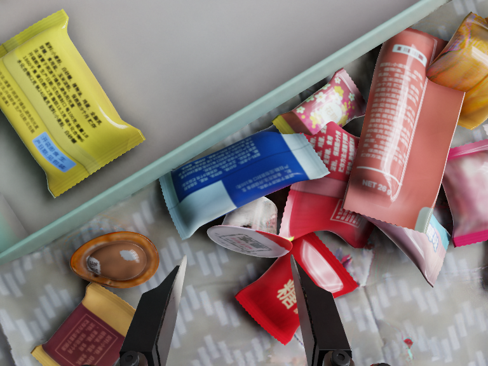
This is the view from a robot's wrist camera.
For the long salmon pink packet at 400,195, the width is 5cm.
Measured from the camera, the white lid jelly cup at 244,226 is 16cm away.
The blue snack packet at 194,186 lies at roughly 17cm from the camera.
